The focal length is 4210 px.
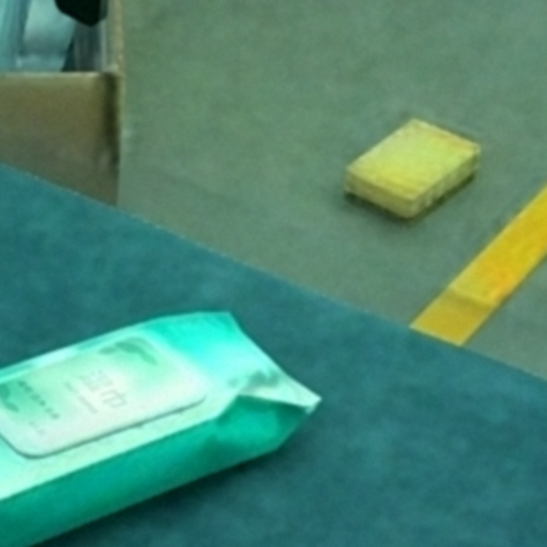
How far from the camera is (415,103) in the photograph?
11.497 feet

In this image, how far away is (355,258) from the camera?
10.893ft

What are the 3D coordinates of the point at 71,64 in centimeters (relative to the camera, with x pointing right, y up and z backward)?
(-15.6, 16.2, -325.8)

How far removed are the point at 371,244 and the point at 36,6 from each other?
329 millimetres

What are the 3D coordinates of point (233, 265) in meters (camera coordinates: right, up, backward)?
(-0.020, 0.004, -2.075)

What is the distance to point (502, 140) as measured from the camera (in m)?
3.470

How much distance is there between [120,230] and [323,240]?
49.20 inches

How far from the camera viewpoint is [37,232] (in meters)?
2.085

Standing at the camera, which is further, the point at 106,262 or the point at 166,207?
the point at 166,207

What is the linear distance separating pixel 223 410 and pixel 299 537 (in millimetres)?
67

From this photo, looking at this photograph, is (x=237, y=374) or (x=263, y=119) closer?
(x=237, y=374)

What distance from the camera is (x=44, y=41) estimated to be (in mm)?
3225

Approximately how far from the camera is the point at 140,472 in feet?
6.234

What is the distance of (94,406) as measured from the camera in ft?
6.235

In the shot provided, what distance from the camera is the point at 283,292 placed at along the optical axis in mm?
2060

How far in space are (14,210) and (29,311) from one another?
0.274 ft

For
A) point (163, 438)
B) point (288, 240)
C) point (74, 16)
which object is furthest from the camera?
point (288, 240)
